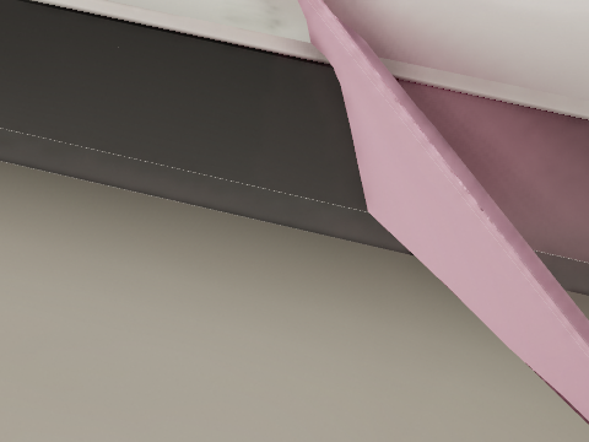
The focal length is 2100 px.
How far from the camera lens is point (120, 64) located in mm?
422

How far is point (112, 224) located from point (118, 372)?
104 millimetres

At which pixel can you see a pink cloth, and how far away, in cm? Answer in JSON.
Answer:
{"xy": [449, 240], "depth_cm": 41.2}

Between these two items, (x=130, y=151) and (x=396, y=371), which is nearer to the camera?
(x=130, y=151)

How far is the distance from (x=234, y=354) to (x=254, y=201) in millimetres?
98

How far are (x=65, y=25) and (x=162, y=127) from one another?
3.6cm

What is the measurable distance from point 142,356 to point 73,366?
1.32 inches

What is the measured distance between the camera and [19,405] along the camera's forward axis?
657 mm

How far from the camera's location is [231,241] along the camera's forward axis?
1.622 feet

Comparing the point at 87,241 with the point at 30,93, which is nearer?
the point at 30,93

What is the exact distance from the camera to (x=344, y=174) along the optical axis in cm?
43.4

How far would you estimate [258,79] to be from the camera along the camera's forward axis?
1.345ft

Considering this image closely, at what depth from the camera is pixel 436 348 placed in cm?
51.6

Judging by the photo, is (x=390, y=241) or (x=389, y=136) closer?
(x=389, y=136)

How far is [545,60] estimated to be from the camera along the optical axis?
380mm

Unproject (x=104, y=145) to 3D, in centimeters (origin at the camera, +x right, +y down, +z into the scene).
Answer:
(-4.1, -1.6, 45.6)

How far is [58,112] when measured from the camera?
1.471ft

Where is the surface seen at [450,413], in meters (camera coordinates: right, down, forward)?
(0.041, 0.050, 0.552)
